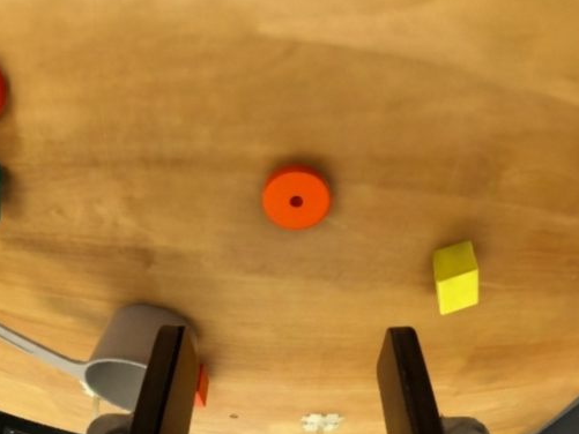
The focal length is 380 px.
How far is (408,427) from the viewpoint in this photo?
6.8 cm

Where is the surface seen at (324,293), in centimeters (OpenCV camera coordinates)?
(2.4, 5.4, 26.1)

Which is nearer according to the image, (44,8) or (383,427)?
(44,8)

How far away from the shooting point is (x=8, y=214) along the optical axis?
0.712 feet

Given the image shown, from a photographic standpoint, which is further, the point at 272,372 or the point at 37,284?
the point at 272,372

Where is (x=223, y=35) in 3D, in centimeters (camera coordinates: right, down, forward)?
(-3.1, -8.6, 16.3)

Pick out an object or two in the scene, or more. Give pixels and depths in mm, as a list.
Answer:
- yellow block (464, 276): 214 mm
- white peg stand (316, 424): 381 mm

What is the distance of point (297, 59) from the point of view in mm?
170

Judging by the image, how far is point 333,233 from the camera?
0.755 ft

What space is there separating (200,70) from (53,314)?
0.816 ft

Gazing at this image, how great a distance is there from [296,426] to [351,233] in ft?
0.94

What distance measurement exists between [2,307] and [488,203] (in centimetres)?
41.2

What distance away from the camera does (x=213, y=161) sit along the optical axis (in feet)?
0.66

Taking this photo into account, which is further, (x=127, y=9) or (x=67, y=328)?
(x=67, y=328)

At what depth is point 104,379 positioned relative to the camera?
0.26 m

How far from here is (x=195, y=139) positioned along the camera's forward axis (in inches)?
7.61

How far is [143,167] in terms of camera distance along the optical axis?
0.20 meters

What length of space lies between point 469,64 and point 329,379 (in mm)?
286
